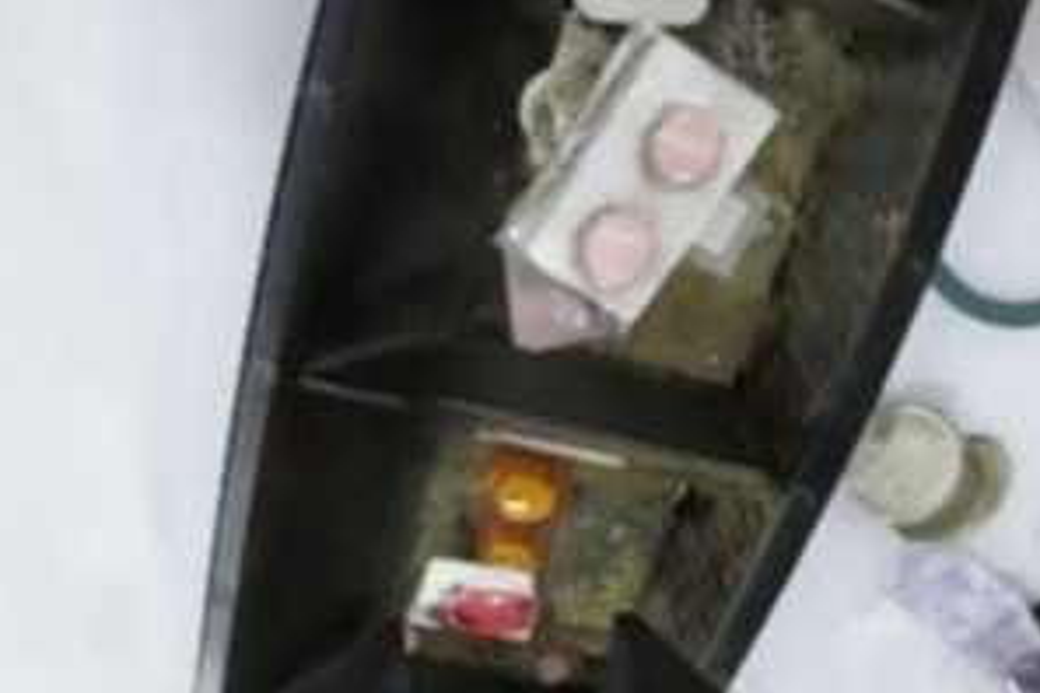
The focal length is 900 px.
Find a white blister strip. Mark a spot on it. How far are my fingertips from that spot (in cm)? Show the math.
Where the fingertips would meet: at (509, 652), depth ≈ 11.3 cm
White blister strip: at (614, 246), depth ≈ 12.9 cm
Ahead = object depth - fingertip depth = 12.9 - 11.3 = 1.6 cm
Right of the fingertips ≈ 1.6 cm
Down from the fingertips ≈ -5.5 cm
Straight-line distance = √(ahead² + right² + down²) = √(1.6² + 1.6² + (-5.5)²) = 5.9 cm
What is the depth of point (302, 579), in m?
0.148
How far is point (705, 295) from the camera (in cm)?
14.0
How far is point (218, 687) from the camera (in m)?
0.132
